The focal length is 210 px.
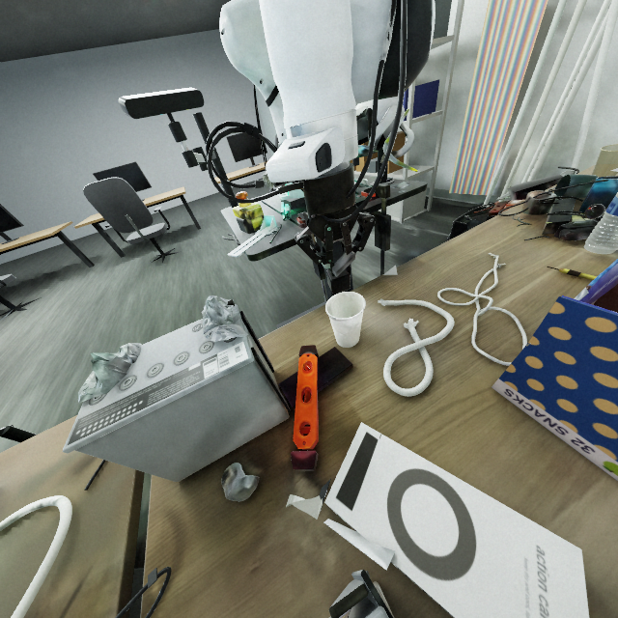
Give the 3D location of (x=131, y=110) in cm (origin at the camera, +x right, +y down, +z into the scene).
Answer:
(-35.6, -39.9, 42.5)

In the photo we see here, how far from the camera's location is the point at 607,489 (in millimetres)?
267

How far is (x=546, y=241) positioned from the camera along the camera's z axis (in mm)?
646

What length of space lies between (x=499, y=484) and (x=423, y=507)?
0.134 metres

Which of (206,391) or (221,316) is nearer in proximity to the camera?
(206,391)

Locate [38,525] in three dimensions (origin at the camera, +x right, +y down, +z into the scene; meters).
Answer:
(-0.466, 0.373, 0.364)

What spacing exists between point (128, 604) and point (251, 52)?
37.36 inches

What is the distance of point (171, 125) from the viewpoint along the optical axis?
48.5 centimetres

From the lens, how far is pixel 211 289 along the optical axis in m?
2.092

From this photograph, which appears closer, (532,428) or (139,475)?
(532,428)

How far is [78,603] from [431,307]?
0.782 metres

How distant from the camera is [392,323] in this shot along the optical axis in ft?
1.754

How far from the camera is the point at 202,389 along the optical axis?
27.4 cm

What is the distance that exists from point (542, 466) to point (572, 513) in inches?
1.83

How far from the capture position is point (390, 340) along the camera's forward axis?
1.638ft

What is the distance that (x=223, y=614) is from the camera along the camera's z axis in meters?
0.257

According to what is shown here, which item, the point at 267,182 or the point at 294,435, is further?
the point at 294,435

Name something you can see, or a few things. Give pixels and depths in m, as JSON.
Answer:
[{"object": "white product box", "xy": [478, 534], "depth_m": 0.226}, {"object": "thin white rope", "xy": [476, 348], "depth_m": 0.433}, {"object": "grey box", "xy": [222, 372], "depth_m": 0.270}, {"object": "orange spirit level", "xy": [307, 411], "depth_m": 0.392}, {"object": "black block", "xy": [338, 362], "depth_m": 0.467}]
